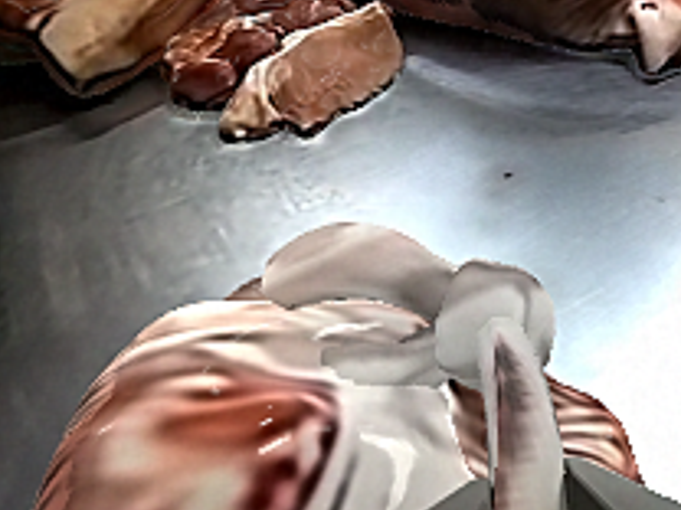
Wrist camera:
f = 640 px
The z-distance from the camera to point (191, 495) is 0.113 metres.
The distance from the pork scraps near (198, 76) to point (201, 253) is 0.119 metres.
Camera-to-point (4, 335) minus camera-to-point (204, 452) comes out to 0.165 metres.
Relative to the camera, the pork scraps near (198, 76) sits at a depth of 0.364 metres.
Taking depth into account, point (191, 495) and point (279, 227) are 0.191 metres apart.
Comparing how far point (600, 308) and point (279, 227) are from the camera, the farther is point (279, 227).
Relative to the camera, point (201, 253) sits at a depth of 0.295 metres.
